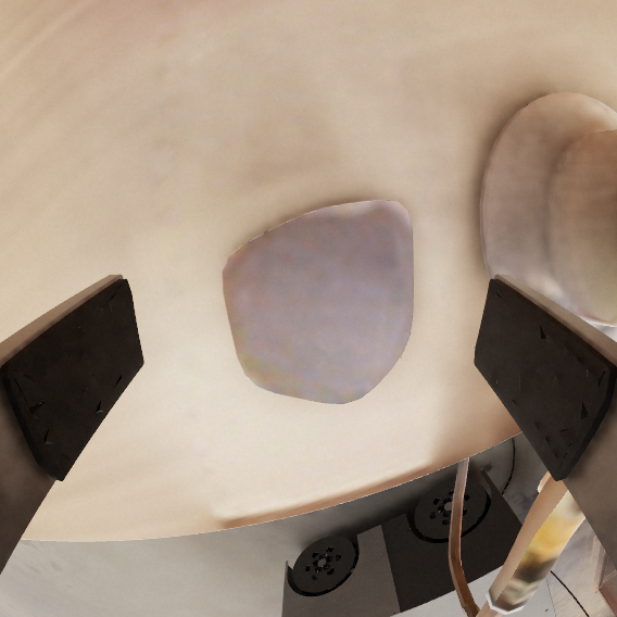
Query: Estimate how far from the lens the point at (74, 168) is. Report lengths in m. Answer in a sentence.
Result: The scene depth at the point at (74, 168) is 0.116 m.
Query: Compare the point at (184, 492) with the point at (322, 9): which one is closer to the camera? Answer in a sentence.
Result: Between the point at (184, 492) and the point at (322, 9), the one more in the foreground is the point at (322, 9).
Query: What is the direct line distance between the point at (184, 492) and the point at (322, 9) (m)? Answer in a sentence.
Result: The point at (184, 492) and the point at (322, 9) sit about 0.219 m from each other.
